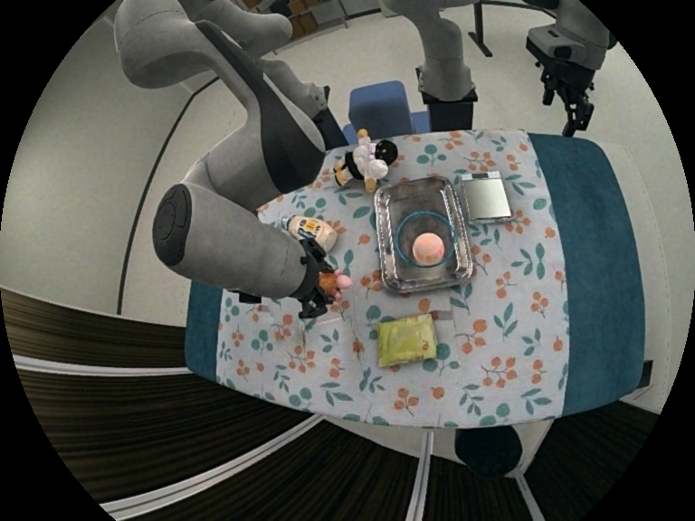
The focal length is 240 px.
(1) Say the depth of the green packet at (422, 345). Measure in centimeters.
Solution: 42.7 cm.
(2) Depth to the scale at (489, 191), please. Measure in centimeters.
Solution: 45.5 cm.
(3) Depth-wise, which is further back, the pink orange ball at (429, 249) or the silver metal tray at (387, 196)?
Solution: The silver metal tray.
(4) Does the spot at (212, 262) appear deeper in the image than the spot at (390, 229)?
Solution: No.
